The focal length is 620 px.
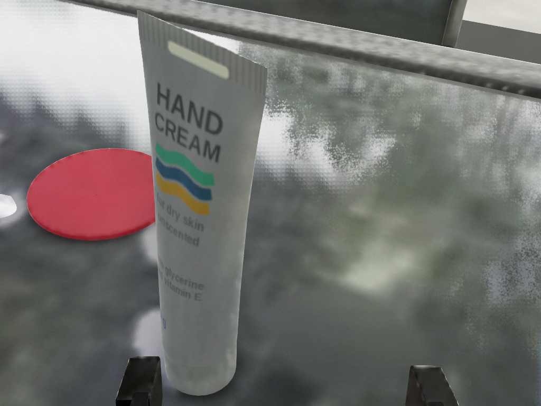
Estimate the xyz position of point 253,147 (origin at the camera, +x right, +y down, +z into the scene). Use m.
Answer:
(-0.005, -0.017, 0.191)

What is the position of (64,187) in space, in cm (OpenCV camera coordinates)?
(-12.7, -1.0, 38.1)

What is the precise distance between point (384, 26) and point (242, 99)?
63.3cm

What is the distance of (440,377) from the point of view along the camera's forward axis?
6.69 inches

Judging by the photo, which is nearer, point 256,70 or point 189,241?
point 256,70

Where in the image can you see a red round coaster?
[85,206]

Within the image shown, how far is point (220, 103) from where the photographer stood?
0.189 m

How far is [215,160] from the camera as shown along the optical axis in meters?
0.199

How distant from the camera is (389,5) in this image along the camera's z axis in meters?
0.759

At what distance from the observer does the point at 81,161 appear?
403mm

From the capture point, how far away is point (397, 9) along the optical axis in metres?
0.756

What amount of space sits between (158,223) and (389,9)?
2.010ft

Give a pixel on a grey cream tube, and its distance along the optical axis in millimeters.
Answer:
(209, 206), 209 millimeters

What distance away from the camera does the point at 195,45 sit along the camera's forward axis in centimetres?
18.6

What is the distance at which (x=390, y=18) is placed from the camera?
763 mm

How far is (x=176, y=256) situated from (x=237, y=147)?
57mm

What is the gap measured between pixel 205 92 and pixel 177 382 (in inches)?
5.53

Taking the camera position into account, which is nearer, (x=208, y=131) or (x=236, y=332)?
(x=208, y=131)

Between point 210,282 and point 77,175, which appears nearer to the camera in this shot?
point 210,282
